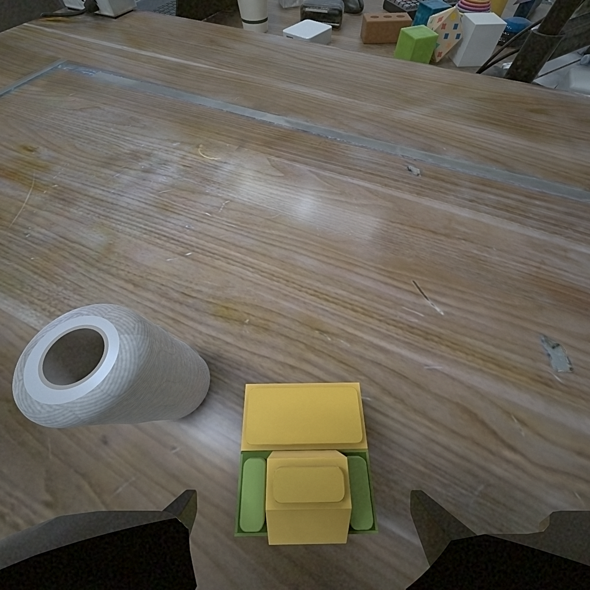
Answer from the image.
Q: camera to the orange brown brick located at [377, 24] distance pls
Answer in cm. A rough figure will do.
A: Approximately 56 cm.
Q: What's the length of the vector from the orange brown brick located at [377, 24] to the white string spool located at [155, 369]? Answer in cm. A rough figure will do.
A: Looks like 83 cm.
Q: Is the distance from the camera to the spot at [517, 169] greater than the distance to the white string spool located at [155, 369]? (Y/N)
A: Y
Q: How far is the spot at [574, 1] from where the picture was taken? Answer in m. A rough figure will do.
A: I'd estimate 0.35 m.
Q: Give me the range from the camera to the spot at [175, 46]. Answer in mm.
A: About 457 mm from the camera.
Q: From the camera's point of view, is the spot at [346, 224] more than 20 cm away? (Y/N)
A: Y
